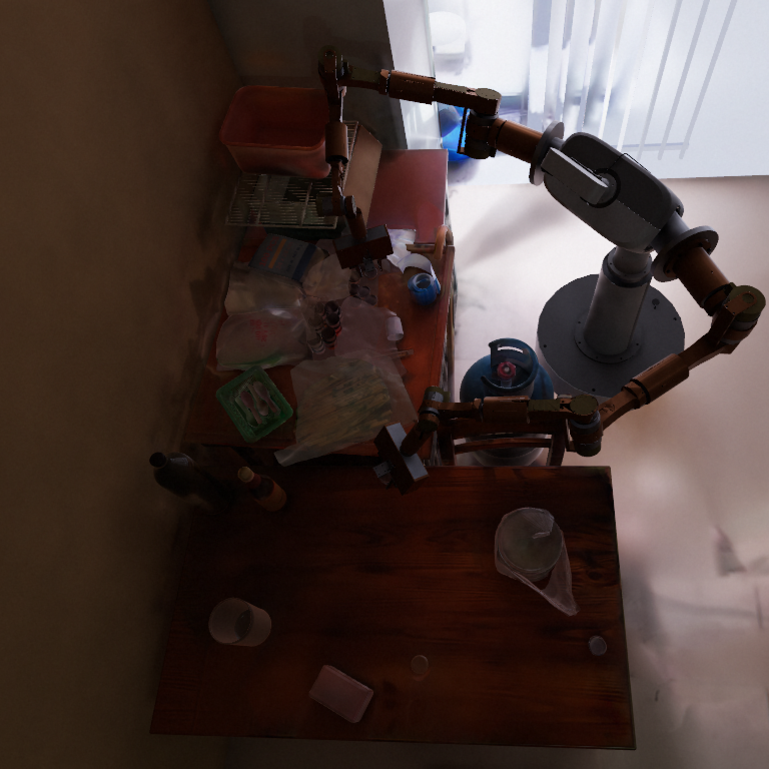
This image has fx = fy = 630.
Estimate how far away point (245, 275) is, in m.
1.962
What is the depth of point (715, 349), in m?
1.414
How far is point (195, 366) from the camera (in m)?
1.822
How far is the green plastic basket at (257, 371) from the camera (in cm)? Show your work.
True span ≈ 14.8 cm
Edges: (231, 419), (277, 388)
Span in the image = √((277 − 231)² + (419 − 388)²) = 55 px
Depth = focal length × true span / span in the image = 630 × 14.8 / 55 = 169.5 cm
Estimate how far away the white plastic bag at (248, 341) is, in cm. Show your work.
True span ≈ 27.0 cm
Edges: (216, 347), (306, 332)
Span in the image = √((306 − 216)² + (347 − 332)²) = 91 px
Depth = focal length × true span / span in the image = 630 × 27.0 / 91 = 186.9 cm
